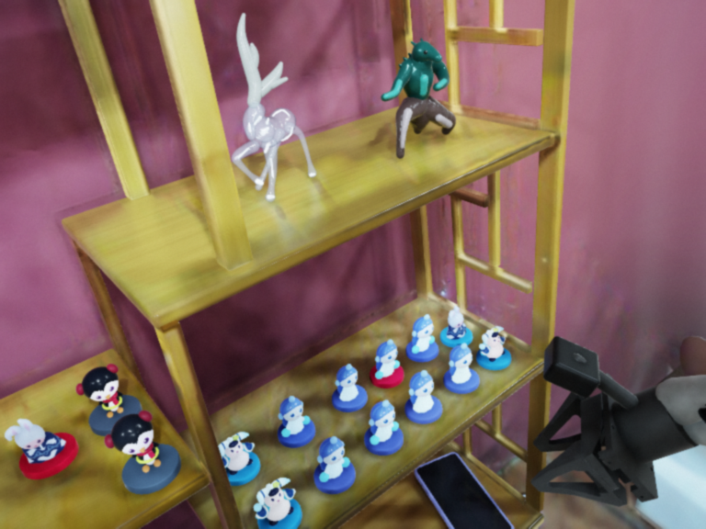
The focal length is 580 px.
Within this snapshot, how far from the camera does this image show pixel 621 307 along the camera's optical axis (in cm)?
135.9

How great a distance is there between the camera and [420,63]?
1.861 feet

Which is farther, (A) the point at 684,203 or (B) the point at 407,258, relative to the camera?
(A) the point at 684,203

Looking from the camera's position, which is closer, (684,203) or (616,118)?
(616,118)

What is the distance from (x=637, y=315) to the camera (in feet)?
4.636

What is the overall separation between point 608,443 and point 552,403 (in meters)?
0.933

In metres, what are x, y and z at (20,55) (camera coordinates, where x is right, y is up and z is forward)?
(-0.302, 0.190, 0.524)

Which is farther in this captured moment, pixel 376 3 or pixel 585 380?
pixel 376 3

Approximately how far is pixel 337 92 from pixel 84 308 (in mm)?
404

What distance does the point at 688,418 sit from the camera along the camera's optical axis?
466 millimetres

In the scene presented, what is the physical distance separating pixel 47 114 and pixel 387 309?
574 millimetres

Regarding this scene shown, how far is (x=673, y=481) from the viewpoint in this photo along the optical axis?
1.209m

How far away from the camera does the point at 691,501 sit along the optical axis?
1.172 metres

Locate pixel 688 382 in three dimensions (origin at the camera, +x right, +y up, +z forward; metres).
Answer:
(0.268, -0.095, 0.461)

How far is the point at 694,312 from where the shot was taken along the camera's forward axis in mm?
1602

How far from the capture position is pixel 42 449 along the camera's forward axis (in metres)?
0.472

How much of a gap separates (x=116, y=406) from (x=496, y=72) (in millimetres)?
735
